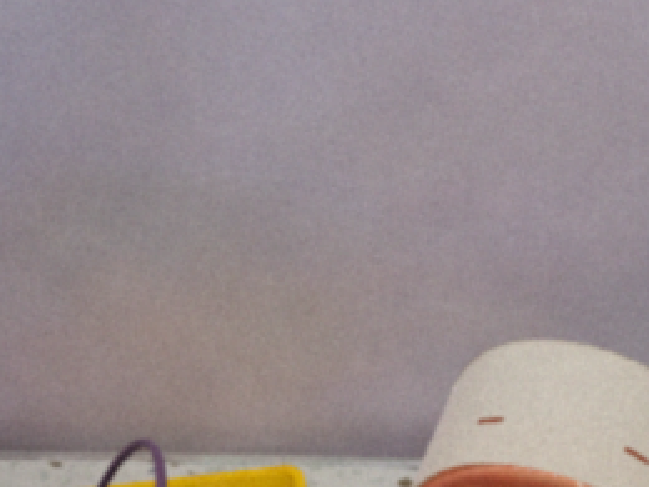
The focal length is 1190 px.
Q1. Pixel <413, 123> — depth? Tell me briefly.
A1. Its depth is about 1068 mm.

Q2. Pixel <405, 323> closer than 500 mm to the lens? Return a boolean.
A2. False

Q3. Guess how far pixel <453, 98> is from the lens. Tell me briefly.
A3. It's roughly 1054 mm from the lens.

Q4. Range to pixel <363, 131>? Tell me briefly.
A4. Roughly 1072 mm.

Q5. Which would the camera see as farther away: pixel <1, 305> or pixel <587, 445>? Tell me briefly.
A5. pixel <1, 305>

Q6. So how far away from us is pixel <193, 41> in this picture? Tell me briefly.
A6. Depth: 1019 mm.

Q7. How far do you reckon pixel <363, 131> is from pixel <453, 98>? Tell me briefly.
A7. Close to 83 mm.

